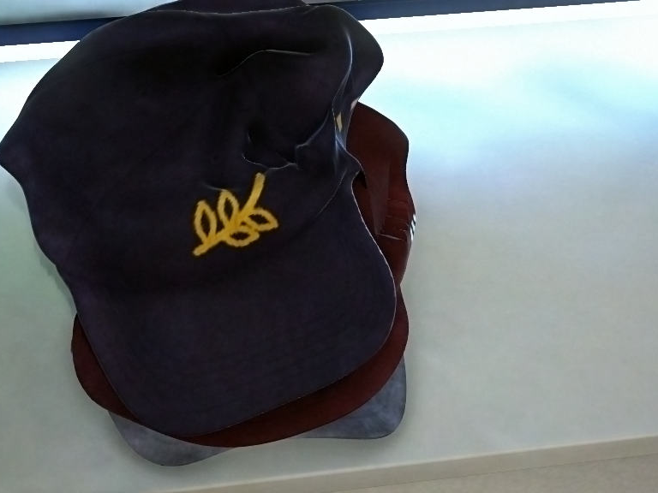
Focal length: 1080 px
Q: distance between the dark blue cap @ (218, 189) and the spot at (612, 141)? Measure in millimeters. Number only. 341
Estimate, in the real 3D scene, the distance from the spot at (484, 177) to the spot at (20, 411). Measure in millimeters. Number only. 336
Tell me how far into the scene the spot at (612, 141) sits, measured from the camera. Measure in millimeters. Number only. 759
Would you say the spot at (20, 411) is behind the spot at (484, 177), depth-wise, from the camera's view? no
Quick check: how far is the spot at (184, 124) from the spot at (164, 170)? Measure in millimeters. Number only. 29
